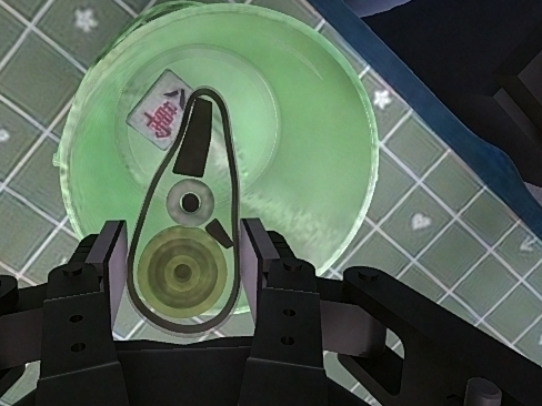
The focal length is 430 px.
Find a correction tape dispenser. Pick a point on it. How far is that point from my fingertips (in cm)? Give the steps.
Where the fingertips would meet: at (184, 250), depth ≈ 15.3 cm
Correction tape dispenser: at (188, 202), depth ≈ 15.2 cm
Forward = object depth - fingertip depth = 15.2 - 15.3 = -0.1 cm
Right of the fingertips ≈ 0.1 cm
Down from the fingertips ≈ -1.7 cm
Total distance = sqrt(forward^2 + right^2 + down^2) = sqrt((-0.1)^2 + 0.1^2 + (-1.7)^2) = 1.7 cm
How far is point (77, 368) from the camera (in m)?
0.07
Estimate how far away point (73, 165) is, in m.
0.19
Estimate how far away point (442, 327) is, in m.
0.09
